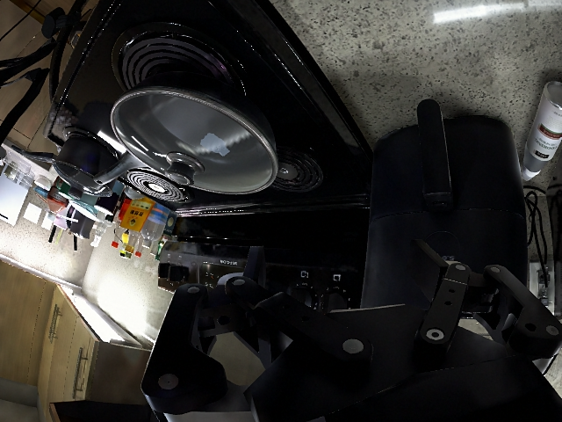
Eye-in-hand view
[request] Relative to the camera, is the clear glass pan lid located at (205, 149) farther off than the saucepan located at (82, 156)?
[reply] No
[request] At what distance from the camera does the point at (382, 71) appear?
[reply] Around 327mm.
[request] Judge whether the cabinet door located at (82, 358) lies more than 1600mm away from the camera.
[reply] No
